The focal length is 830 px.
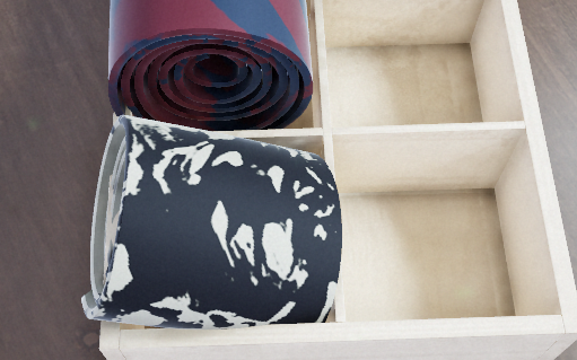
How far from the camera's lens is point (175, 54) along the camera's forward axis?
0.947 ft

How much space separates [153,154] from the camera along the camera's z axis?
262 mm

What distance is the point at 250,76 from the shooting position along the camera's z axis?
0.310 metres

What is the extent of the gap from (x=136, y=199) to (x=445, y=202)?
0.489 feet

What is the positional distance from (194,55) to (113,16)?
32 millimetres

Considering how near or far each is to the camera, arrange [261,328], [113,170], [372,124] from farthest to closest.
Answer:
[372,124], [113,170], [261,328]

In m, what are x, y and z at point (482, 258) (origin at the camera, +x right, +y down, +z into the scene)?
(0.079, 0.032, 0.337)

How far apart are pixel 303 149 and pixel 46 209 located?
11.6 centimetres

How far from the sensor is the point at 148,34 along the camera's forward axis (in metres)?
0.267

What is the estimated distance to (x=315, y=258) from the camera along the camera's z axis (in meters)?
0.273

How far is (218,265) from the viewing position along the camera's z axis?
0.259 metres

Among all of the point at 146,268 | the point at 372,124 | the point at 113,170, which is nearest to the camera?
the point at 146,268

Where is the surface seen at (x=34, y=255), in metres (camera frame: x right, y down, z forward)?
(-0.105, 0.031, 0.339)

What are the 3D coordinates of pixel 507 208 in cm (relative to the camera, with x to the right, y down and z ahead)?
(8.8, 1.1, 33.4)

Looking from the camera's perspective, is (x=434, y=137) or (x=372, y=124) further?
(x=372, y=124)

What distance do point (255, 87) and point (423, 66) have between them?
0.338 feet

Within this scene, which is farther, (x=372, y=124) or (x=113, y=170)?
(x=372, y=124)

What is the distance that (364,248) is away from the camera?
13.34 inches

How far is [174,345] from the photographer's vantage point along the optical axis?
26.9 centimetres

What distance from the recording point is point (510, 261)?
33.1cm

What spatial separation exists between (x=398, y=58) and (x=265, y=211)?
0.468 feet

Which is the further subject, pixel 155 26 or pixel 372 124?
pixel 372 124

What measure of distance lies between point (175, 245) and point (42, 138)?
13.8cm
